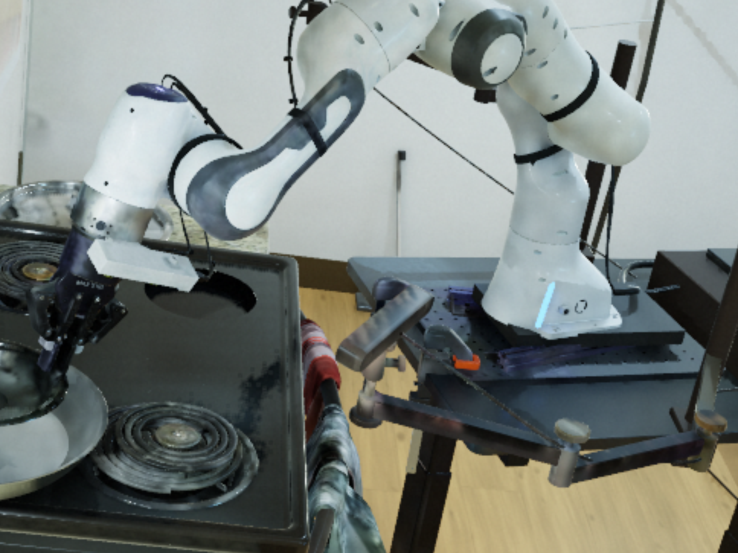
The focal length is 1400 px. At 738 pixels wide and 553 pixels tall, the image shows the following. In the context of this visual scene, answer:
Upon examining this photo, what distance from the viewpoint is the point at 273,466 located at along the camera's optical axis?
68.09 inches

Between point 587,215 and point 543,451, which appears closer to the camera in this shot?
point 543,451

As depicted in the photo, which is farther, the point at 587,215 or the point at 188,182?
the point at 587,215

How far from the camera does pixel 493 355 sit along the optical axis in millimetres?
2114

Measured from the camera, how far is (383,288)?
2224mm

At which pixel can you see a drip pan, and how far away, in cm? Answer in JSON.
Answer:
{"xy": [20, 396], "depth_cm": 164.7}

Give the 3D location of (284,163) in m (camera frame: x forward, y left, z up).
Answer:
(1.602, 0.097, 0.129)

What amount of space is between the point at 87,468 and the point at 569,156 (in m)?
0.890

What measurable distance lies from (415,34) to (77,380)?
595 millimetres

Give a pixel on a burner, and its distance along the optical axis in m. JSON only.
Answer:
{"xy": [188, 437], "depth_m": 1.706}

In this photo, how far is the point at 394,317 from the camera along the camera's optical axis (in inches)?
61.91

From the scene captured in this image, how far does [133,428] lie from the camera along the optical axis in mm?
1723

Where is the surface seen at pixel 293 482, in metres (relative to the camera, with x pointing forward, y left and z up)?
(1.689, 0.092, -0.250)

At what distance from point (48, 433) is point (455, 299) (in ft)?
2.660

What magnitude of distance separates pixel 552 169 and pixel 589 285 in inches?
7.78

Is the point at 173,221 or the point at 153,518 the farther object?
the point at 173,221

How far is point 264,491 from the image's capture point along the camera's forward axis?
1679 millimetres

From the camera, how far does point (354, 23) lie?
1.674 metres

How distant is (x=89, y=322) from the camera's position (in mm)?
1655
